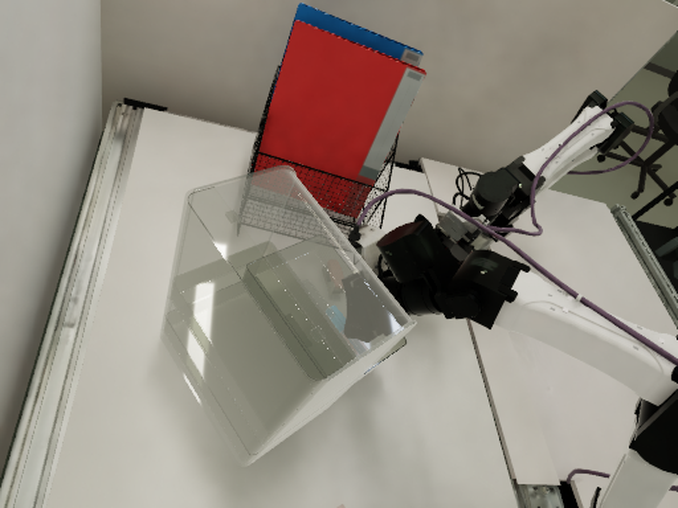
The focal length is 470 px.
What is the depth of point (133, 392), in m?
0.666
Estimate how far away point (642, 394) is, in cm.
48.3
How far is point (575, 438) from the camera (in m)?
0.906
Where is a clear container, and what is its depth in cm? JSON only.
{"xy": [298, 318], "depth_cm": 45.8}
